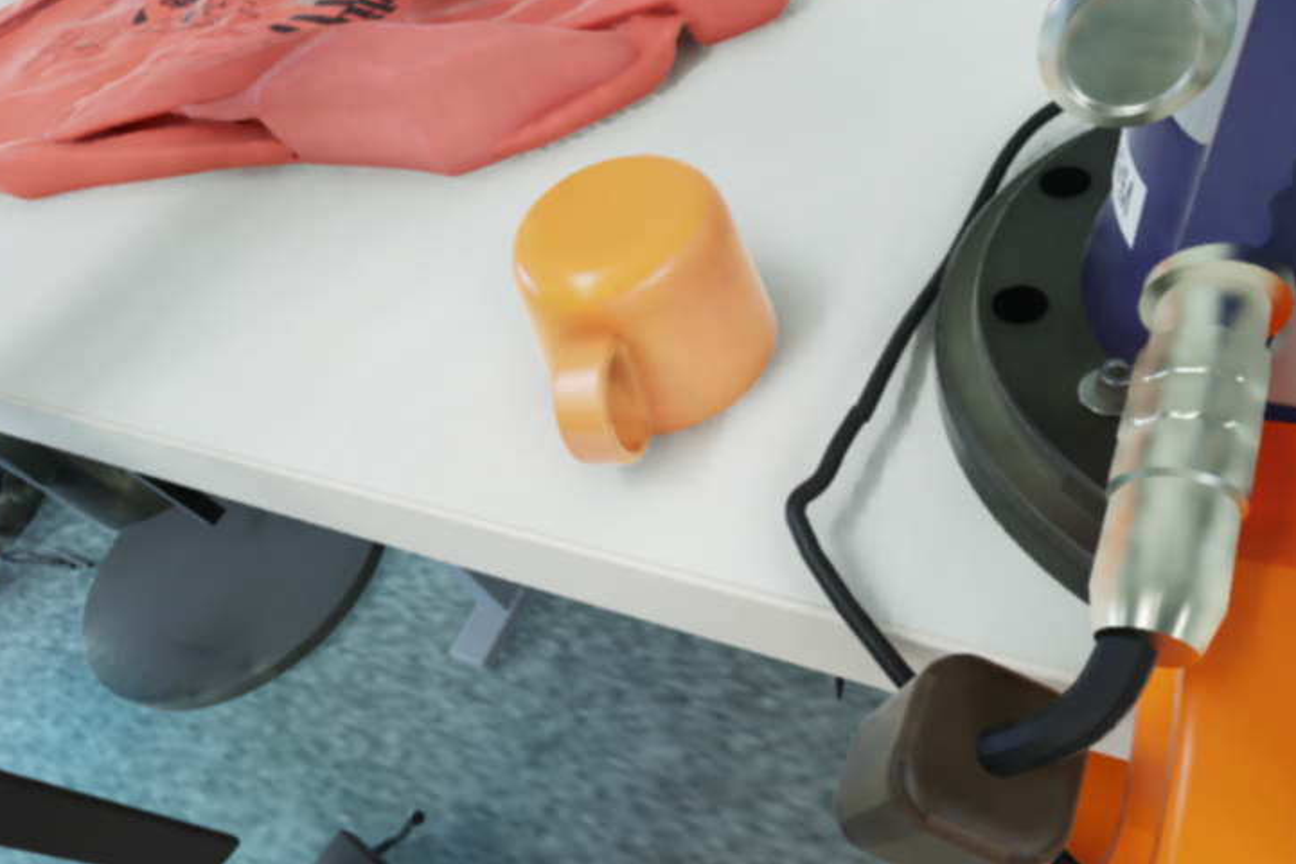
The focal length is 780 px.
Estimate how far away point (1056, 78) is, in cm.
8.7
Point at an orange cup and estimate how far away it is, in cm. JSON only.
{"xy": [633, 286], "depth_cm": 15.6}
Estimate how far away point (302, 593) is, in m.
1.180
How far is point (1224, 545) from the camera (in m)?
0.083
